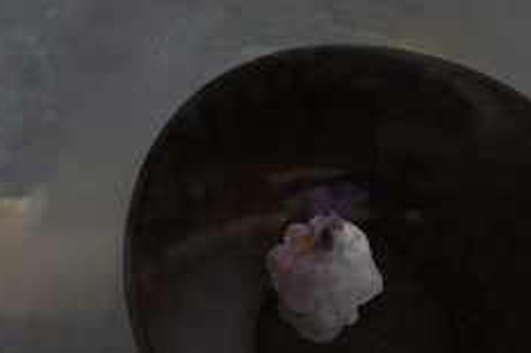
1. Jaw opening for the crumpled wrapper? Give it in millimeters.
94
2. What depth does the camera see the crumpled wrapper at? Give it in millimeters.
305
